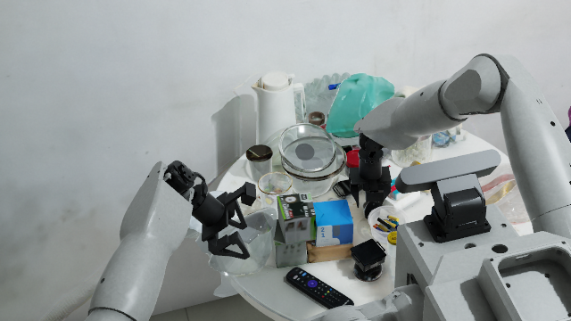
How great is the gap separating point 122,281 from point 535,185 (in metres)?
0.730

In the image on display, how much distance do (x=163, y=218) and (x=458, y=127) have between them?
1056mm

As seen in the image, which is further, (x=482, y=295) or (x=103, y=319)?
(x=103, y=319)

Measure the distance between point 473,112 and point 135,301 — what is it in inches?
30.37

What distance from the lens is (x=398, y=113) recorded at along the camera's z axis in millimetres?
1683

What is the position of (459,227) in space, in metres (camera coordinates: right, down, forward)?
(0.281, 0.109, 1.227)

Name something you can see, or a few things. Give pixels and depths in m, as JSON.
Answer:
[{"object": "black remote", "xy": [324, 293], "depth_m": 1.770}, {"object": "black gadget", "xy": [369, 255], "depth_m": 1.791}, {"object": "glass pot lid", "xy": [305, 140], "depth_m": 2.053}]

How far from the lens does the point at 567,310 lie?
1.019 m

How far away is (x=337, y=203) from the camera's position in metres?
1.882

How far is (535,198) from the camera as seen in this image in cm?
133.0

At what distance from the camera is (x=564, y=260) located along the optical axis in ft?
3.463

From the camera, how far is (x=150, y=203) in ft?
4.490

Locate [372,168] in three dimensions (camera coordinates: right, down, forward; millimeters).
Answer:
(215, 19, 1878)

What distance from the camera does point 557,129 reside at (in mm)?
1353

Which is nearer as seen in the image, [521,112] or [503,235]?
[503,235]

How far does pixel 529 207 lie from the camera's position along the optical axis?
4.421 feet

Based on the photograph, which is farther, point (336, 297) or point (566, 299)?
point (336, 297)

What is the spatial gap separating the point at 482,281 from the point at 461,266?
5.4 cm
